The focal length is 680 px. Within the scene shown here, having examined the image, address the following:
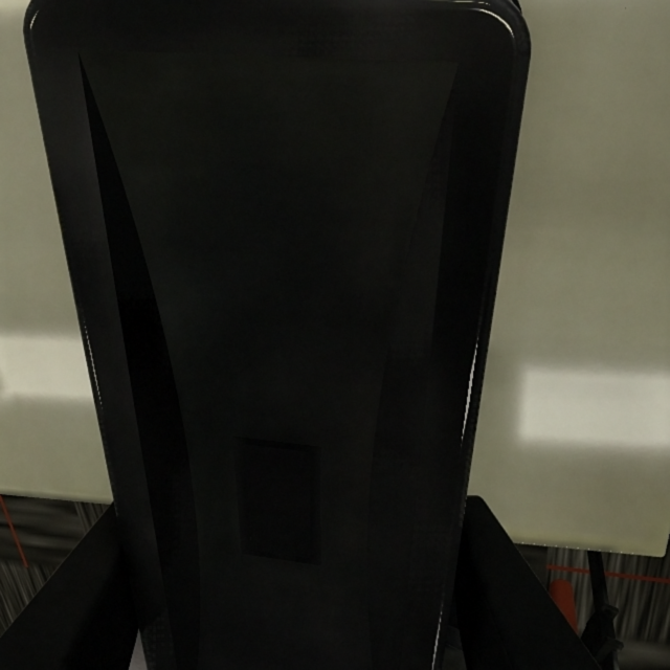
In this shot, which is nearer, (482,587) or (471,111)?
(471,111)

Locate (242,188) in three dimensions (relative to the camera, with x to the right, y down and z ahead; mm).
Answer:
(-9, -15, 69)

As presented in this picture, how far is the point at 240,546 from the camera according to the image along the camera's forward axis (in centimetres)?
9.6

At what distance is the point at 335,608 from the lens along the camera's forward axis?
0.10 metres

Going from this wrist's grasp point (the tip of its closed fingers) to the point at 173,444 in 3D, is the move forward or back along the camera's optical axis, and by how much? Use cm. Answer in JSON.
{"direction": "back", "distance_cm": 2.7}

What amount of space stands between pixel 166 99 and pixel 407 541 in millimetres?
60

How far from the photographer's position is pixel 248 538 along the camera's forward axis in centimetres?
9.5

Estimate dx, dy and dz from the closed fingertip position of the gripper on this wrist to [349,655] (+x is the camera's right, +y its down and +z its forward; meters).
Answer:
(0.010, 0.018, -0.012)

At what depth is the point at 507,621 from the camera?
0.09 metres

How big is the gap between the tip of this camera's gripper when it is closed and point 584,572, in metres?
1.64

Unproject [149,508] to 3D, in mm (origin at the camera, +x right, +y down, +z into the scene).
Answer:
(-26, 24, 94)

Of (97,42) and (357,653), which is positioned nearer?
(97,42)

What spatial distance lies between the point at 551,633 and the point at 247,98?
0.07 m

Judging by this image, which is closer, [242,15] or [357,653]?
[242,15]

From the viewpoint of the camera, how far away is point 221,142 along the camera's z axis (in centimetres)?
6.7

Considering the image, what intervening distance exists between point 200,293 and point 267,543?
39mm

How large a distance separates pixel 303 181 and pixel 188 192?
12 mm

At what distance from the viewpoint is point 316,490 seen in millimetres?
88

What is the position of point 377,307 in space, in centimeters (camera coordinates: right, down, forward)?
(0.5, -0.3, 7.3)

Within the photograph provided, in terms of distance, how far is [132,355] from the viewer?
82 millimetres

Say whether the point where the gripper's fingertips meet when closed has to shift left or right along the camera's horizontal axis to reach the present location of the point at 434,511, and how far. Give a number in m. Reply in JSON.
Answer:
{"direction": "right", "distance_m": 0.020}

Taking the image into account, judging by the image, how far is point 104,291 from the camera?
0.255 feet

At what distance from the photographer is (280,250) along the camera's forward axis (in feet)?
0.24

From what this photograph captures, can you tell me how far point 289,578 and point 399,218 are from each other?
56 millimetres
